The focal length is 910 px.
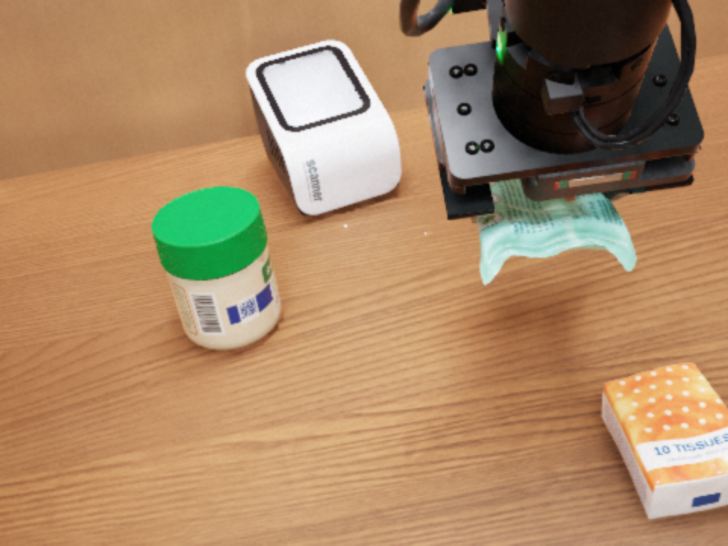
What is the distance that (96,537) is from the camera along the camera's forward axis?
1.531 ft

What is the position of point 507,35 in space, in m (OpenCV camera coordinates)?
(0.051, -0.085, 0.329)

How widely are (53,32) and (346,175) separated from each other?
0.280 m

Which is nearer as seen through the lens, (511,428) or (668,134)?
(668,134)

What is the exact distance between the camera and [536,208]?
0.447 meters

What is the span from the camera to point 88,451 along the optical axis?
518 mm

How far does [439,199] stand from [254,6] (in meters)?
0.228

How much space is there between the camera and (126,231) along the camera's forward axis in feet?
2.318

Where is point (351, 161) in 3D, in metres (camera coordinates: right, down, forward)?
(-0.009, -0.081, 0.667)

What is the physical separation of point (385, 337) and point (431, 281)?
61 millimetres

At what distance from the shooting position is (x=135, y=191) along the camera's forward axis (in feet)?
2.478

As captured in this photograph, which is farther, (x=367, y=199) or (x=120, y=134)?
(x=120, y=134)

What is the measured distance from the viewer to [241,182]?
0.745 m

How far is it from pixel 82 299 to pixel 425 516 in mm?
313

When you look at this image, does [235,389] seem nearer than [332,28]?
Yes

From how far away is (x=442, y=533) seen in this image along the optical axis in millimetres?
443

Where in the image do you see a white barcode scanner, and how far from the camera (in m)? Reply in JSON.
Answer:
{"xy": [325, 167], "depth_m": 0.662}

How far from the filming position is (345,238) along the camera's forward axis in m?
0.660

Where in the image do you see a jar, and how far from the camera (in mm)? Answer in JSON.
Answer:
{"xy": [211, 302], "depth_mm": 546}
